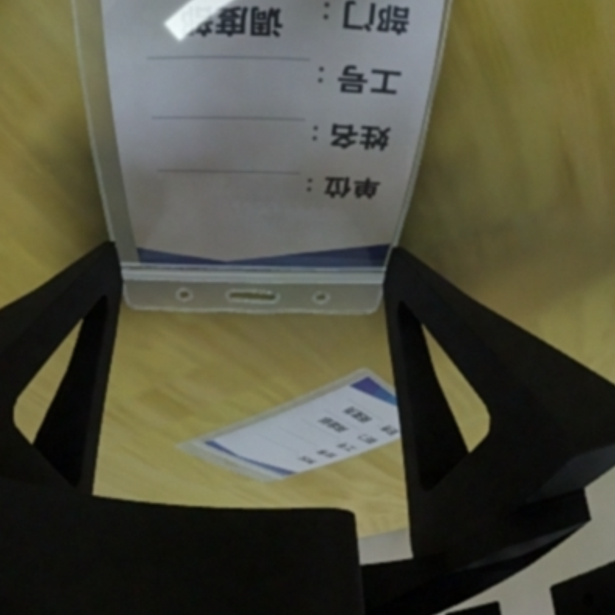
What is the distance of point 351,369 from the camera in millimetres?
177

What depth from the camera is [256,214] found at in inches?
4.01

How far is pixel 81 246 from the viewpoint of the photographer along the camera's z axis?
0.396ft

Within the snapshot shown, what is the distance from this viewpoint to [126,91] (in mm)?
75

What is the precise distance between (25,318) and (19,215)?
64mm

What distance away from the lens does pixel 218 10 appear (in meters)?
0.07

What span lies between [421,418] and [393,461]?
17.3 cm

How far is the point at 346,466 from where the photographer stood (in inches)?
10.21

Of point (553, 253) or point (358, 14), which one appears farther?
point (553, 253)

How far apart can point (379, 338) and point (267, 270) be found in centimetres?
6.3

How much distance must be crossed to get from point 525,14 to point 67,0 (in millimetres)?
106

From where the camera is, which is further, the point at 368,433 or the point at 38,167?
the point at 368,433

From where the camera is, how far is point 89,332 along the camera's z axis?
0.329 feet

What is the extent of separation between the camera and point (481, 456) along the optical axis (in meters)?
0.07

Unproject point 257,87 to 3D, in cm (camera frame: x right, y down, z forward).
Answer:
(-0.9, -4.3, 7.8)

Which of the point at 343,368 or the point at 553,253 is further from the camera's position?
the point at 343,368

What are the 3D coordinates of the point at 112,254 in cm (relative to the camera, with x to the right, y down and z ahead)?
(-5.0, -1.3, 10.5)
